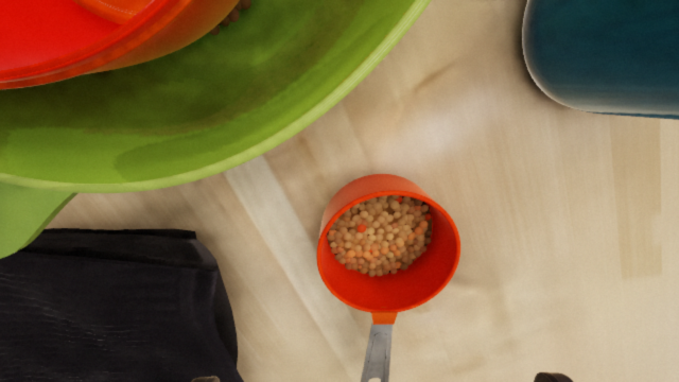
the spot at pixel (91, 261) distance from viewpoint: 134 mm
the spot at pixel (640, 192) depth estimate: 161 mm
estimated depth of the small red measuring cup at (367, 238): 161 mm
